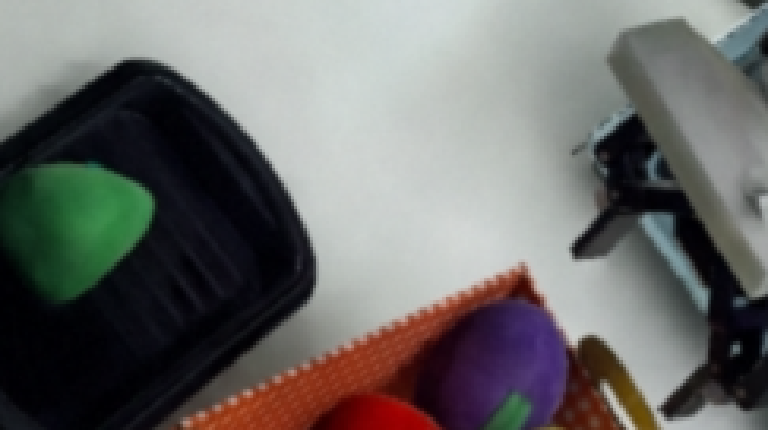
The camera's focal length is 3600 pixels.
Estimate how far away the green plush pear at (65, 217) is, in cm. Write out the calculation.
Physical span ≈ 6.7 cm
Edges: (13, 271), (113, 170)
Apparent span = √((113 − 13)² + (271 − 170)²) = 142 px
Depth = focal length × physical span ÷ apparent span = 3600 × 6.7 ÷ 142 = 169.9 cm
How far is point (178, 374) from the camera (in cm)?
174.9
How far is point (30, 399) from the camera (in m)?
1.716
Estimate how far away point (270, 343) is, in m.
1.846
